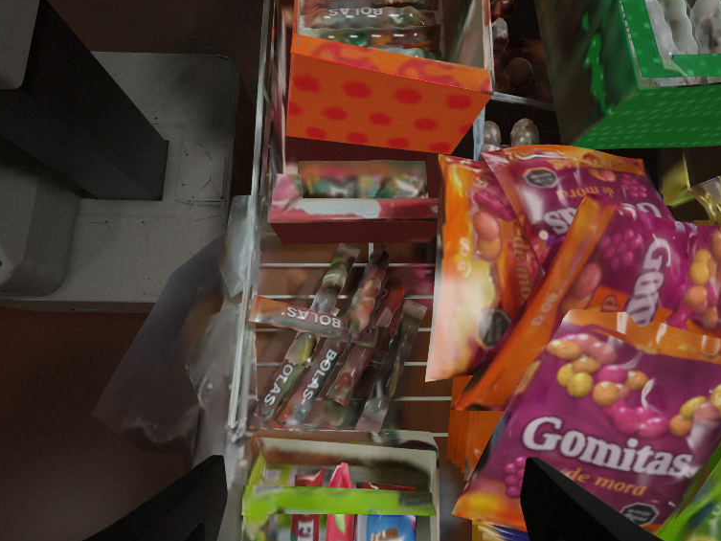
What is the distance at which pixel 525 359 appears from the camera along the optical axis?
7.66 inches

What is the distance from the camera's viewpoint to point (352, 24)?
30.7 cm

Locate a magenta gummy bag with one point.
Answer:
(600, 268)

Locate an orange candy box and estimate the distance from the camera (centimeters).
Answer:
[332, 76], 23.4 centimeters

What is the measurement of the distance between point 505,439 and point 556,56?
9.80 inches

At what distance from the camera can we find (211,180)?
2.560ft

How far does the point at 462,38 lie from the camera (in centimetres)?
27.9

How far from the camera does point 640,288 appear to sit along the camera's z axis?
195 millimetres

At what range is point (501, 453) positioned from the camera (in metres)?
0.20

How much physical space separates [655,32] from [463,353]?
0.814 ft

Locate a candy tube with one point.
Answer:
(265,412)

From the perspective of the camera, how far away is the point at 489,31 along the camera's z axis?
0.776 ft

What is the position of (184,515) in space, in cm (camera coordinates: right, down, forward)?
(-3.5, 4.9, 8.3)

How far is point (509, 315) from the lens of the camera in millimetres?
209

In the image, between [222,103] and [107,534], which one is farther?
[222,103]

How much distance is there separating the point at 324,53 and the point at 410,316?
7.37 inches

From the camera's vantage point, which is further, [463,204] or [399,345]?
[399,345]

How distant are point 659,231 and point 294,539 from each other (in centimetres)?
28.0

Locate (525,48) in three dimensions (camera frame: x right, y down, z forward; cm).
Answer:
(12.9, -17.4, 32.9)

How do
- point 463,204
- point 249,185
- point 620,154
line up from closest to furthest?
1. point 463,204
2. point 620,154
3. point 249,185
